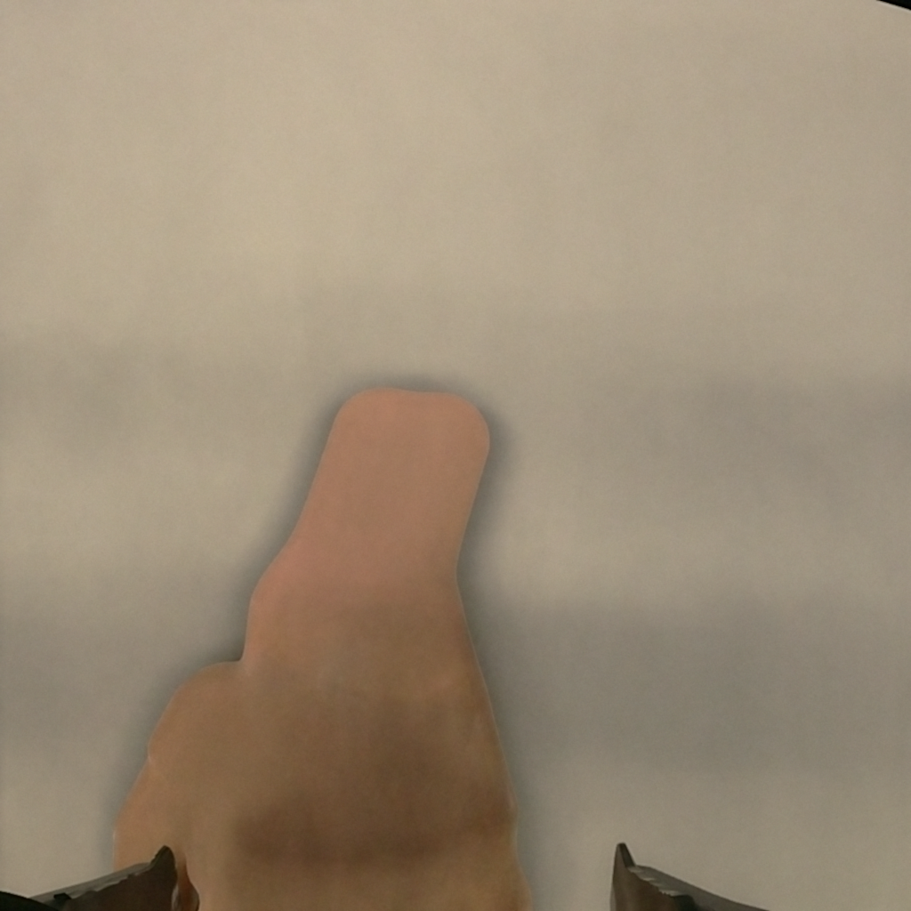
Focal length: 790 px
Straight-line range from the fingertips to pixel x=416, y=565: 5.6 cm.
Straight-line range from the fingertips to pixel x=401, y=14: 19.9 cm.
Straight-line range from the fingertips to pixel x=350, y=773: 2.6 cm.
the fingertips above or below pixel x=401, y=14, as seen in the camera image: Below.
